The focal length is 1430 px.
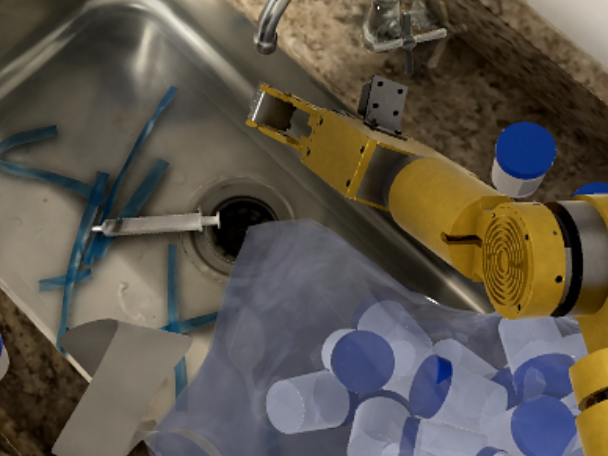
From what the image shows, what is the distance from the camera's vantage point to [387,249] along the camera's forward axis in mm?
1339

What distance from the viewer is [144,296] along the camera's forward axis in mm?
1324

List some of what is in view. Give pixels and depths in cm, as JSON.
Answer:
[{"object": "curled strip", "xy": [118, 350], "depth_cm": 110.8}, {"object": "blue strip", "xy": [91, 204], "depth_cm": 134.7}, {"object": "chrome tap", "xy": [387, 18], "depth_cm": 119.4}]

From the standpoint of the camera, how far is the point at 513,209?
774mm

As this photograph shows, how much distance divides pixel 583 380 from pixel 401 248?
58.8cm

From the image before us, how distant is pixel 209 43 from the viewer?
139.6cm

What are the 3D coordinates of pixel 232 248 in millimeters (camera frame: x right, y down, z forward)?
(-68, 20, 1369)

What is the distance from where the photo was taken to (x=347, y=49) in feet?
4.061

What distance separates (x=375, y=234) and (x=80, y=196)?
28.2cm

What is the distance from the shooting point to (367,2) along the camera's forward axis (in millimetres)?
1255

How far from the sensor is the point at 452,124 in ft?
3.978

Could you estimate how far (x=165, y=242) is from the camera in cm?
134.7

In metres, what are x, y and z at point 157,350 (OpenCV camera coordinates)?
(-0.114, 0.096, 1.112)
